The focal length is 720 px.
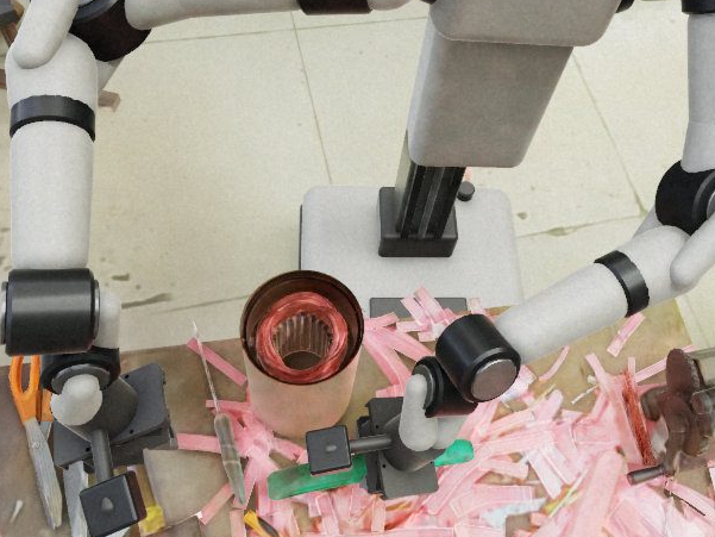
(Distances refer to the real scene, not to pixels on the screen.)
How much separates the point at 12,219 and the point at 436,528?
560 mm

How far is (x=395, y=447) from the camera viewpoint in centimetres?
75.1

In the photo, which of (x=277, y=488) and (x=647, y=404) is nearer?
(x=277, y=488)

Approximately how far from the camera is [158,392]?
699mm

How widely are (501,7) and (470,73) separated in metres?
0.138

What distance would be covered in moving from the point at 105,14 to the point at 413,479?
0.535 meters

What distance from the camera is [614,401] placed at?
0.938 meters

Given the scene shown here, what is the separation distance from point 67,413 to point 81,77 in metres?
0.275

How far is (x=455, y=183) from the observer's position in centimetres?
126.9

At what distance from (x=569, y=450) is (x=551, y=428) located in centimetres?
3.4

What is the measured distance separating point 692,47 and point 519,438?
20.01 inches

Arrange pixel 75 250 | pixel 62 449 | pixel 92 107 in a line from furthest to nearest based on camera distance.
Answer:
pixel 62 449 > pixel 92 107 > pixel 75 250

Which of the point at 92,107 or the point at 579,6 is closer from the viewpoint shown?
the point at 92,107

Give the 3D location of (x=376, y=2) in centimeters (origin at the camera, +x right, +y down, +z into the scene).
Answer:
(1.6, -23.2, 61.5)

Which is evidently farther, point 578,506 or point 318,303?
point 578,506

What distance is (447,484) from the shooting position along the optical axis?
881 millimetres

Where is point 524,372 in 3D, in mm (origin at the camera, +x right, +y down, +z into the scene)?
(219, 134, 949)

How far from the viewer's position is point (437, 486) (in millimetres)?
783

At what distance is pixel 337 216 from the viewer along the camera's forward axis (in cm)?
156.3

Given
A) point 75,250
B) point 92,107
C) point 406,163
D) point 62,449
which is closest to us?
point 75,250

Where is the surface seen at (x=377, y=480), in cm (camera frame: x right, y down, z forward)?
(2.3, 21.6, 77.5)

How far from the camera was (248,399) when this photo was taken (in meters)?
0.917

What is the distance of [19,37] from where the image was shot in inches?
23.52
